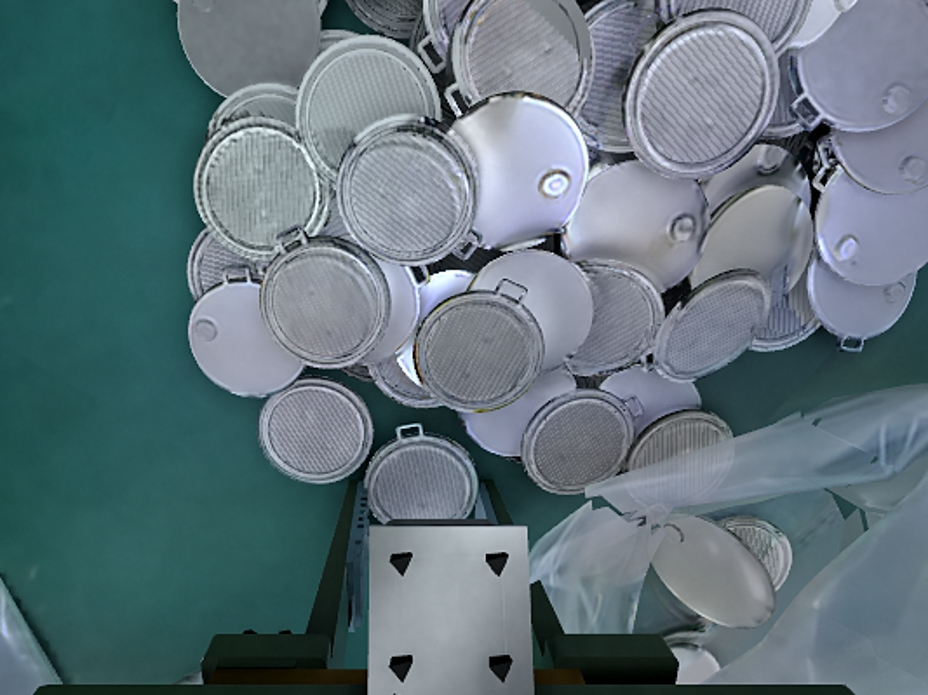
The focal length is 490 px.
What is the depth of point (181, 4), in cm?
14.3
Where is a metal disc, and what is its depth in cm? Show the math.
Location: (418, 474)
Edge pixels: (365, 475), (476, 467)
Size in pixels = sqrt((476 - 365)^2 + (475 - 467)^2) = 111 px
Actual size: about 4.0 cm
Depth = focal length * actual size / size in pixels = 490 * 4.0 / 111 = 17.7 cm
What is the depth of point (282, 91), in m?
0.15
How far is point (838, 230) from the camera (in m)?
0.15
